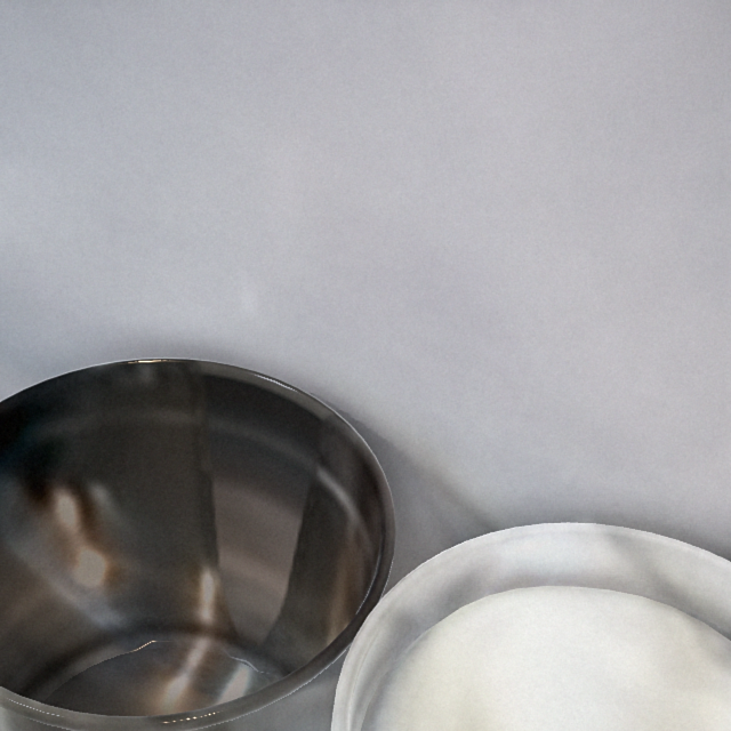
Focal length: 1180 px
> i need the depth for the spot at 88,699
Report lengths in inches.
Approximately 9.9 inches
> From this vantage point, how far off is the spot at 466,667 in inches?
Approximately 6.8 inches
> Hey, which is nearer the camera, the spot at 417,661 or the spot at 255,506?
The spot at 417,661
> For the spot at 596,672 and the spot at 86,408, which is farther from the camera?
The spot at 86,408
> Quick one: depth of the spot at 151,410 in inches?
Approximately 8.7 inches
> how far between the spot at 86,408 and the spot at 88,699
Report lengths in inches.
Approximately 2.8 inches
> Kindly provide the distance between the spot at 417,661 and the spot at 255,506. Report lengths in inches.
Approximately 2.6 inches
